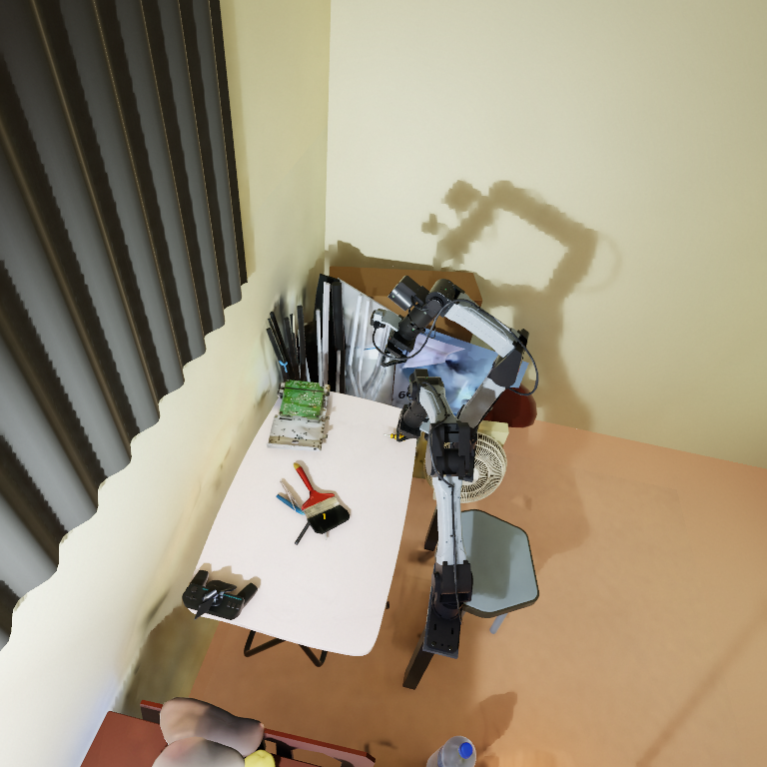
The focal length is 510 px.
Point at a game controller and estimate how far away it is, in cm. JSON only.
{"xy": [209, 599], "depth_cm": 114.5}
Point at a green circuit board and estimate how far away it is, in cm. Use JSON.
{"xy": [296, 400], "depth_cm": 159.6}
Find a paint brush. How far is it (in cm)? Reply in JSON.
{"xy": [332, 508], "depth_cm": 138.8}
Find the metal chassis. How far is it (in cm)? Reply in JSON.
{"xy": [312, 434], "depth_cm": 153.9}
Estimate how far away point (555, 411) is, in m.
2.497
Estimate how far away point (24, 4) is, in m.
0.511
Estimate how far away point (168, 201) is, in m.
0.850
